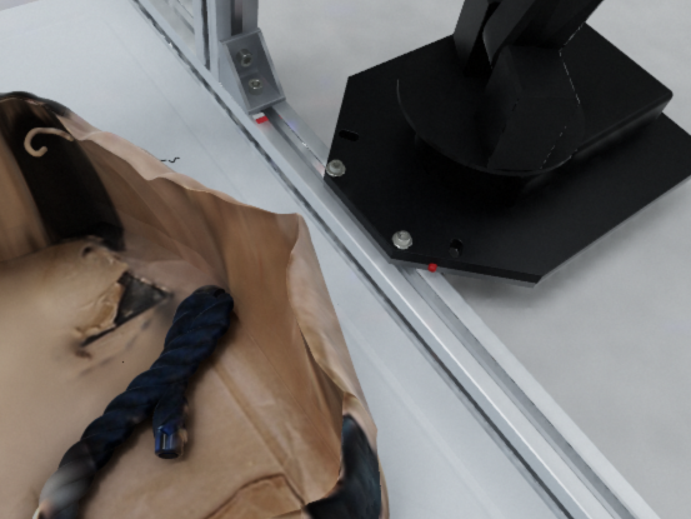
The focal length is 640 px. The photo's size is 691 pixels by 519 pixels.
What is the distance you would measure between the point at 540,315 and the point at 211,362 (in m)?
0.20

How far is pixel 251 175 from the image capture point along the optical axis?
406 mm

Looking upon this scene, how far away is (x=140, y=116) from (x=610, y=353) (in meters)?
0.33

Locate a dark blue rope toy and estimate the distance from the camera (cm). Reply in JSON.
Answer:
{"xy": [180, 353], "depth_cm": 31.2}

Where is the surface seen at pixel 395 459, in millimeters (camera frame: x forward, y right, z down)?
(322, 25, 100)

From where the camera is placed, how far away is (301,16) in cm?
50.6

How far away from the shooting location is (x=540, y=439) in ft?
1.02

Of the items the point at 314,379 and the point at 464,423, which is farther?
the point at 464,423

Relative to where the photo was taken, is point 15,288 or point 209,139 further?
point 209,139

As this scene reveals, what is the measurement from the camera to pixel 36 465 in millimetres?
297

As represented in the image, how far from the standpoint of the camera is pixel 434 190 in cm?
36.7

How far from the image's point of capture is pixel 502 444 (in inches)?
12.98

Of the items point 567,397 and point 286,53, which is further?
point 286,53

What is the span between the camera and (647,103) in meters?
0.39

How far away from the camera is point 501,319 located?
1.250ft

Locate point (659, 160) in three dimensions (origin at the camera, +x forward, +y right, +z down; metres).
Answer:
(0.406, 0.199, -0.063)

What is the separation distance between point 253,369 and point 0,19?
0.32 meters

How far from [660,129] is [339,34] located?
24.5 cm
